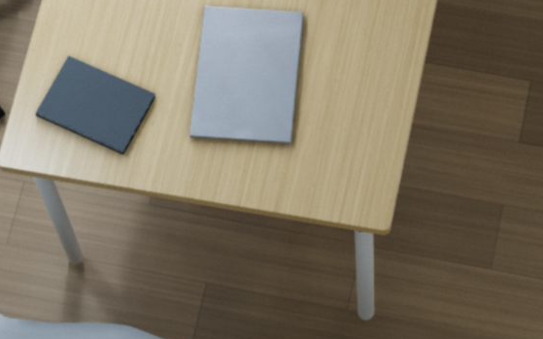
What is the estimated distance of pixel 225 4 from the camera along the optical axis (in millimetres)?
4544

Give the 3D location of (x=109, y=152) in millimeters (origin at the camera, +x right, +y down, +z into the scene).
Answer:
(-341, -37, 4431)

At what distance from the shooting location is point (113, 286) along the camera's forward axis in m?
5.104

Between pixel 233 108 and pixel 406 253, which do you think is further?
pixel 406 253

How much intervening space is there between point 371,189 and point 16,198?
3.870 ft

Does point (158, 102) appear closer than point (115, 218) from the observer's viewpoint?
Yes

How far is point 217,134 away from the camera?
441.7cm

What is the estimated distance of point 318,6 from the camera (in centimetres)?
453.1

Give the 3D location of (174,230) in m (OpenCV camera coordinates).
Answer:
(-0.237, 0.150, 5.148)

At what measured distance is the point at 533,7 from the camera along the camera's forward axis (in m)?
5.321

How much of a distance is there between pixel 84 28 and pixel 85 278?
80.9cm

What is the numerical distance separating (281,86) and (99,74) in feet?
1.276

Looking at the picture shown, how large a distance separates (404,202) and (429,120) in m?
0.226

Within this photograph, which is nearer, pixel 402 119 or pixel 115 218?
pixel 402 119

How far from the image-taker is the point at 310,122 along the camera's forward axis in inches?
174.51

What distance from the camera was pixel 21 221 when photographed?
5177mm

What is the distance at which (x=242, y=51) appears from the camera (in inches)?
176.53
